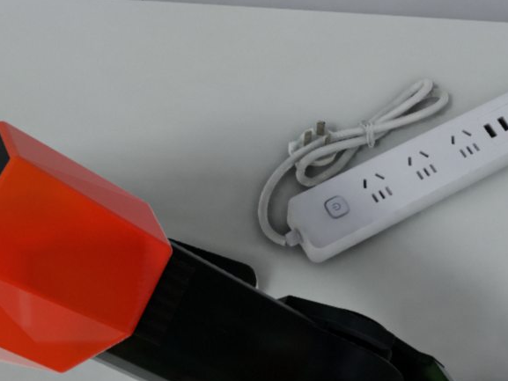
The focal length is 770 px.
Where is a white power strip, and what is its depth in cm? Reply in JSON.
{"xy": [507, 131], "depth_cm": 62.7}
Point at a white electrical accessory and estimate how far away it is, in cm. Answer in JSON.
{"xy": [304, 154], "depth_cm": 61.0}
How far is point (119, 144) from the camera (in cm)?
61.9
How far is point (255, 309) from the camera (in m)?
0.304
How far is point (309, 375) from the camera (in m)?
0.311
